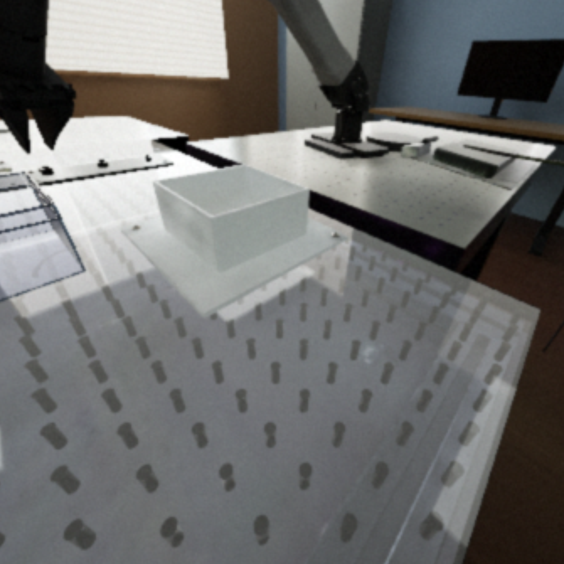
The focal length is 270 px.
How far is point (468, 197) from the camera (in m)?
0.417
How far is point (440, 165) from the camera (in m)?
0.557
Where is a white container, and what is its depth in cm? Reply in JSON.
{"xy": [236, 231], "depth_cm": 22.9}
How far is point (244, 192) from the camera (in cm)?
34.4
